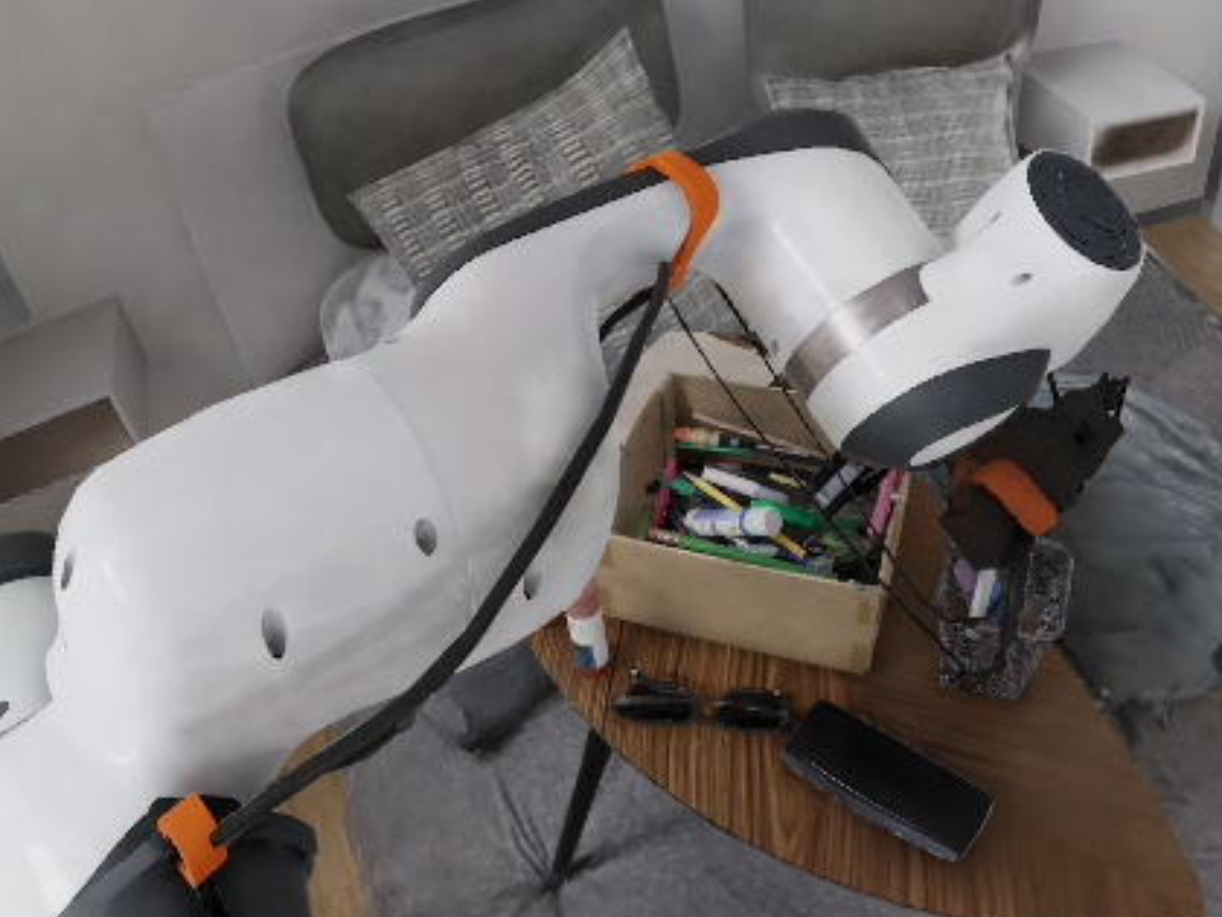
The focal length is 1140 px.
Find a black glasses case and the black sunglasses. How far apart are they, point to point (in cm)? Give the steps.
Black glasses case: pixel (929, 804), depth ≈ 78.5 cm
Black sunglasses: pixel (641, 708), depth ≈ 88.1 cm
Offset across the image ≈ 21.9 cm
Depth offset = 88.1 - 78.5 = 9.6 cm
Distance = √(offset across the image² + depth offset²) = √(21.9² + 9.6²) = 23.9 cm
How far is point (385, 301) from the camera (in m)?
1.782
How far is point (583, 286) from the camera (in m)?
0.401
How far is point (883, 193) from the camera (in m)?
0.498
